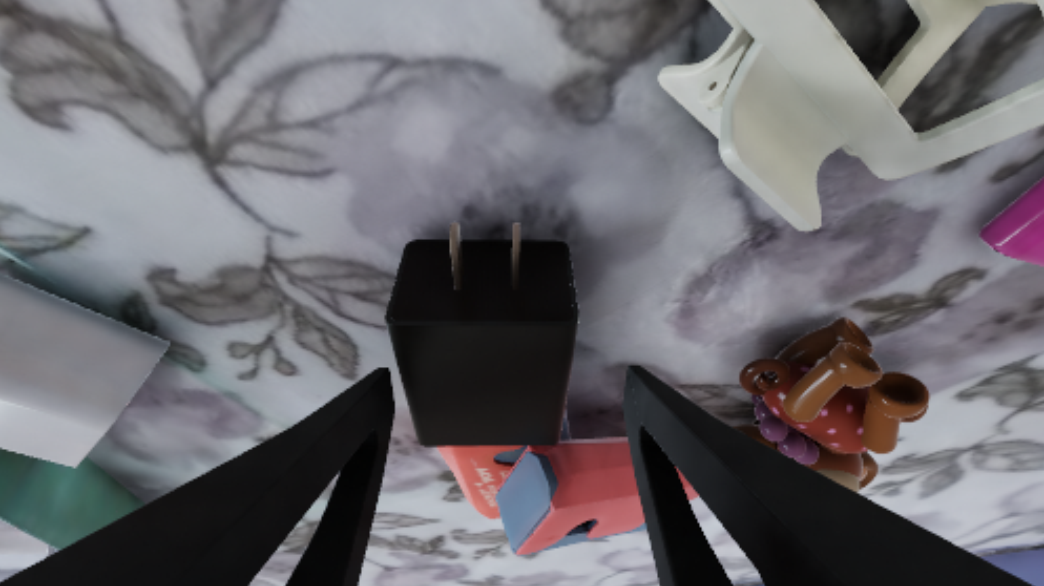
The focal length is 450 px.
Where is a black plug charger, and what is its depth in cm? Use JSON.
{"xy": [473, 297], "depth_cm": 9.8}
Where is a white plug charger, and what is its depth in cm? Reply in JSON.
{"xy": [32, 366], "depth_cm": 10.8}
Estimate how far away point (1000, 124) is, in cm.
6.6
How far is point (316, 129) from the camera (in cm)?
9.6
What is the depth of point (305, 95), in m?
0.091
